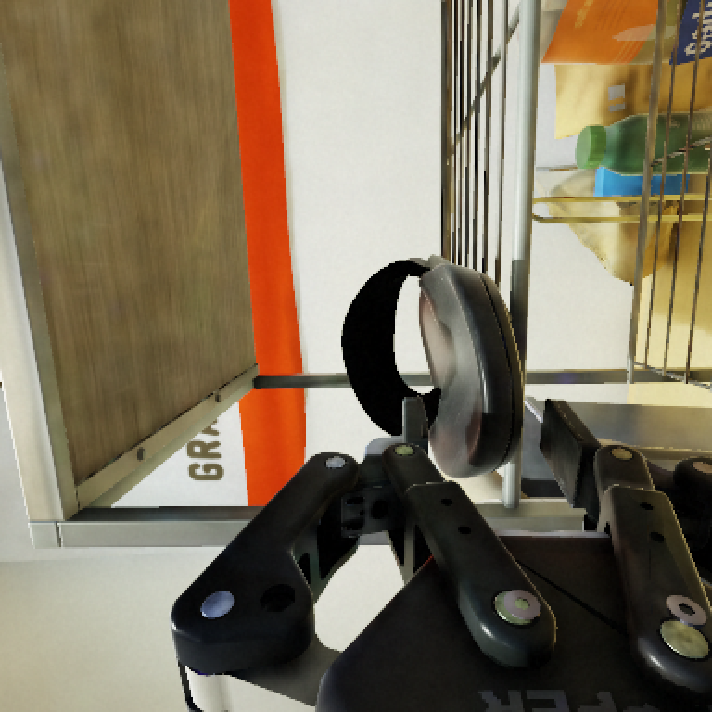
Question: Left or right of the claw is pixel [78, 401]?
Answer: Left, I think.

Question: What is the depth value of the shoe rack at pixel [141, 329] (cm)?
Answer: I'd say 26.9 centimeters.

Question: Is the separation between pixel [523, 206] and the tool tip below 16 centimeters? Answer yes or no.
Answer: yes

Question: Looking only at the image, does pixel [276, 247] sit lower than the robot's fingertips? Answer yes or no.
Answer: No.

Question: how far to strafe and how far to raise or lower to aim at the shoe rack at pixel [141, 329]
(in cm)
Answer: 18.2 centimeters left and 0.6 centimeters up should do it.

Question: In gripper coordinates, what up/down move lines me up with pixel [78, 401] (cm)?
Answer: The up/down offset of pixel [78, 401] from the tool axis, in the end effector's frame, is 1.2 centimeters down.

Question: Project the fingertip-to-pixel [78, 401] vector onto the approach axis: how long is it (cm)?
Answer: Close to 3.7 centimeters.

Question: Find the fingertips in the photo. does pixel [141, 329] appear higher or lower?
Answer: Pixel [141, 329] is higher in the photo.

